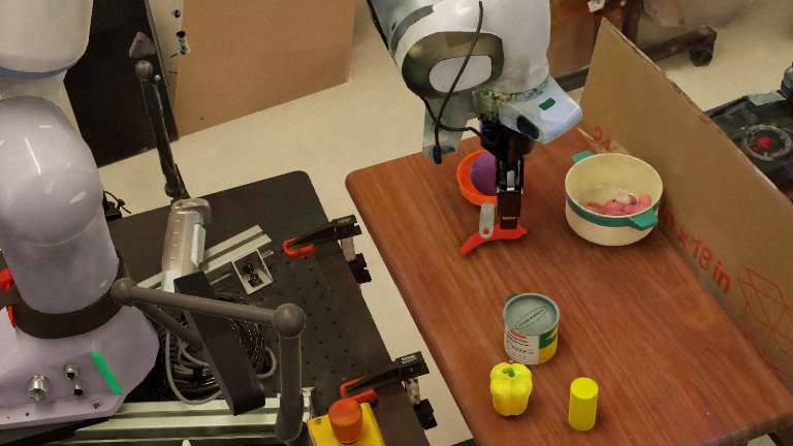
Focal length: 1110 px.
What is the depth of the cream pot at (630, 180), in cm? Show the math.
Real span ≈ 11.8 cm
Opposite edges: (565, 195), (659, 203)
Apparent span = sqrt((659 - 565)^2 + (203 - 195)^2) = 94 px
Depth = focal length * real span / apparent span = 1110 * 11.8 / 94 = 139.3 cm
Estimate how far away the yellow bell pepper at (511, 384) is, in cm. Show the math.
Real span ≈ 5.7 cm
Opposite edges: (511, 364), (511, 414)
Apparent span = 414 - 364 = 50 px
Depth = focal length * real span / apparent span = 1110 * 5.7 / 50 = 126.5 cm
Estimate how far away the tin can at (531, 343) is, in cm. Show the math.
Real span ≈ 6.2 cm
Opposite edges: (503, 342), (556, 345)
Apparent span = sqrt((556 - 503)^2 + (345 - 342)^2) = 53 px
Depth = focal length * real span / apparent span = 1110 * 6.2 / 53 = 129.8 cm
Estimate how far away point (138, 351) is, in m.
1.301
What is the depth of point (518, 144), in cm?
131.2
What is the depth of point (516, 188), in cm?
132.2
